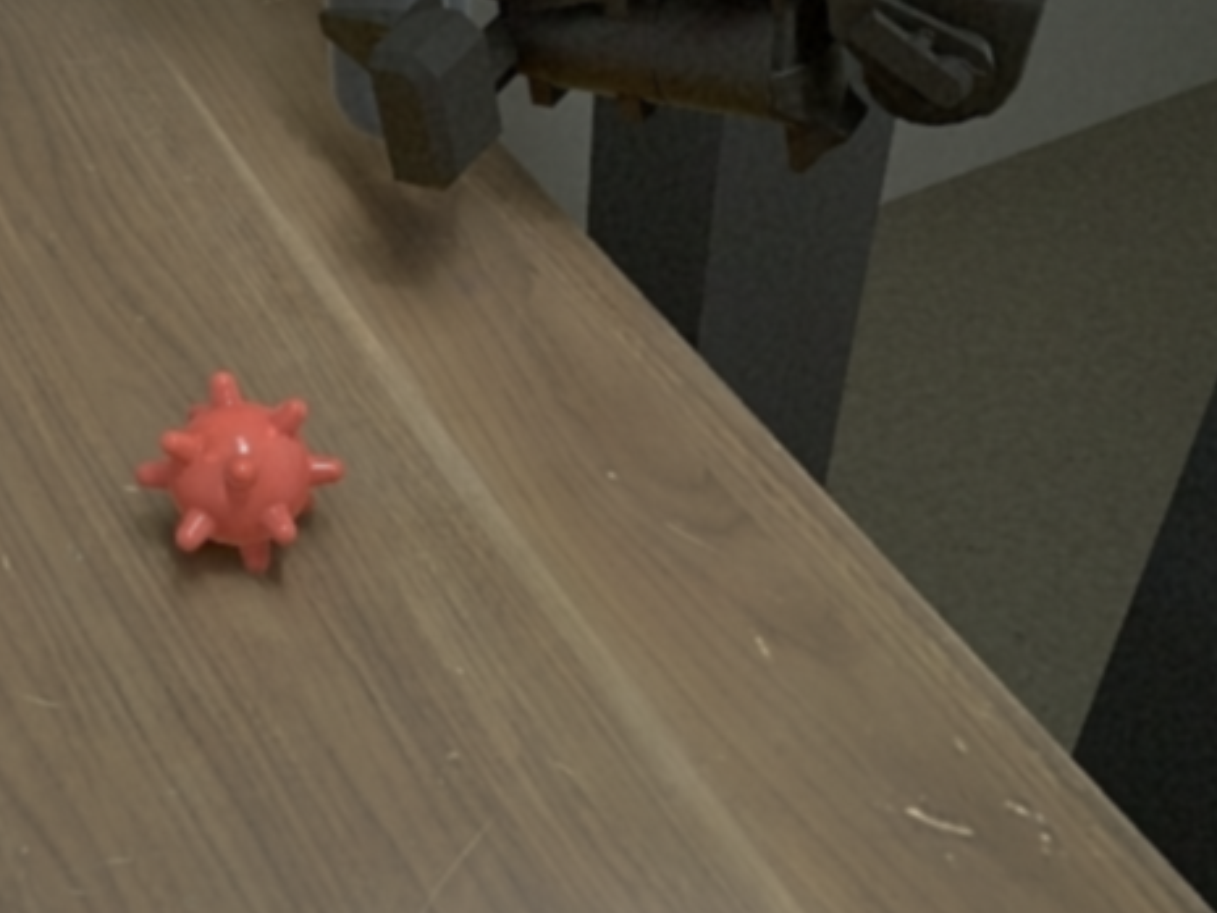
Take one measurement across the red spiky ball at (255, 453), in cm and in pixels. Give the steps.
Real span: about 6.4 cm
Edge pixels: (178, 544), (301, 401)
Apparent span = sqrt((301 - 178)^2 + (544 - 401)^2) = 189 px
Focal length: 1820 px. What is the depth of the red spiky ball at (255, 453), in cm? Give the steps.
Distance from the camera = focal length * real span / apparent span = 1820 * 6.4 / 189 = 61.6 cm
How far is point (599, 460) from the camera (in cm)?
68.3
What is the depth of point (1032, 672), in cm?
168.0
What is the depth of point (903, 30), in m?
0.64
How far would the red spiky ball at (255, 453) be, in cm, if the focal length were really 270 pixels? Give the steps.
Distance from the camera = focal length * real span / apparent span = 270 * 6.4 / 189 = 9.1 cm
